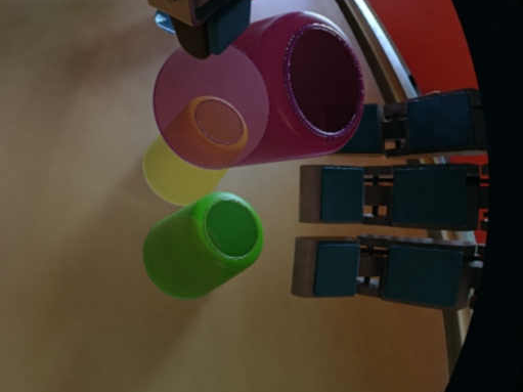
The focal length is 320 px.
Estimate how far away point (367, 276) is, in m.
0.13
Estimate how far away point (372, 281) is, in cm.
13.4
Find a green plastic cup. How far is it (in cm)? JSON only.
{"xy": [207, 244], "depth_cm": 19.4}
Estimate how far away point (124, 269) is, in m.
0.24
